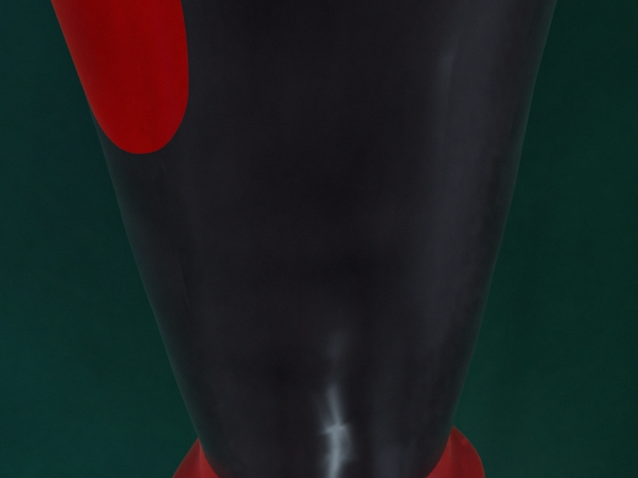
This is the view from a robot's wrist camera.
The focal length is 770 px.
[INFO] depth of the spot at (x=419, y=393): 0.05 m
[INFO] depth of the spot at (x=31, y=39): 0.11 m
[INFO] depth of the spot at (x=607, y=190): 0.12 m
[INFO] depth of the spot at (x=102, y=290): 0.13 m
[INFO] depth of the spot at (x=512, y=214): 0.12 m
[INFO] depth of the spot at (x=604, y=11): 0.11 m
